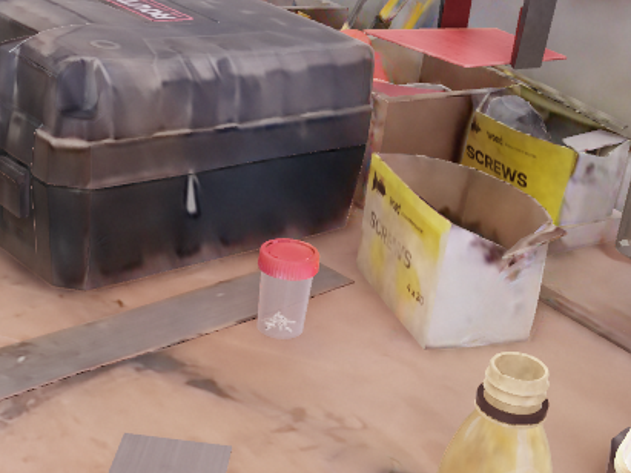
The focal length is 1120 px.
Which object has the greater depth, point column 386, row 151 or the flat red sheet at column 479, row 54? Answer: point column 386, row 151
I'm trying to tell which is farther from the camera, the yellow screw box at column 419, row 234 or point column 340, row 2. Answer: point column 340, row 2
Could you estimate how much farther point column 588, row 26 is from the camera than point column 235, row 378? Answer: 0.329 m
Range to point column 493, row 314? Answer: 0.836 m
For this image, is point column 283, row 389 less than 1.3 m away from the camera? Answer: yes
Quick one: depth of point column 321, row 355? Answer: 0.808 m
